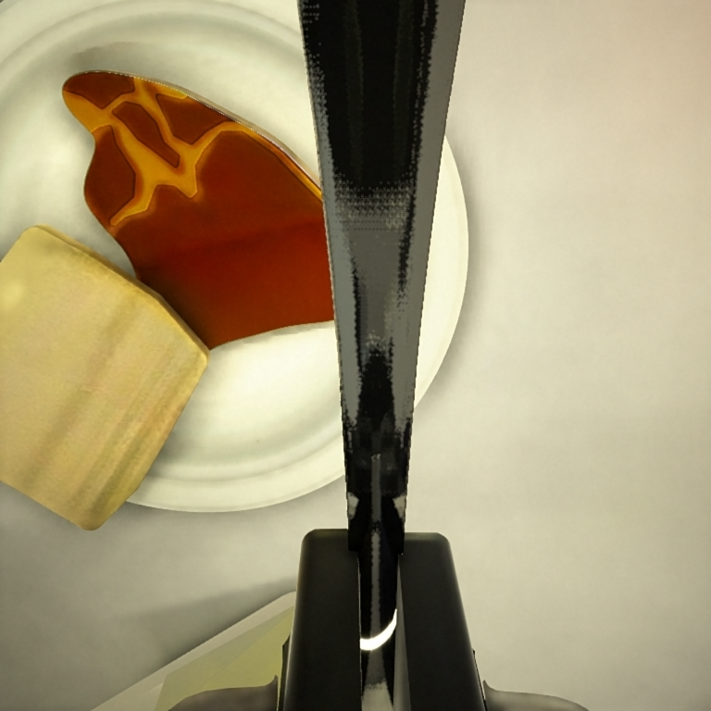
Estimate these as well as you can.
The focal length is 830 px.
> up or down, gripper frame, gripper line to the toy steak located at (220,227), how far
Options: down by 0.03 m | up by 0.03 m
up by 0.03 m
> Is the beige slab located at (109,399) leftwards compared to the claw?
Options: No | Yes
Yes
> Which way is the toy steak located at (220,227) from the gripper, left or right?
Options: right | left
left
> How far away from the viewer does the toy steak located at (220,227) sit?
Options: 0.05 m | 0.22 m | 0.11 m | 0.45 m
0.22 m
> Would moving the gripper 0.09 m in its pointing direction leave it still before the beige slab located at (109,399)?
Options: Yes | No
Yes
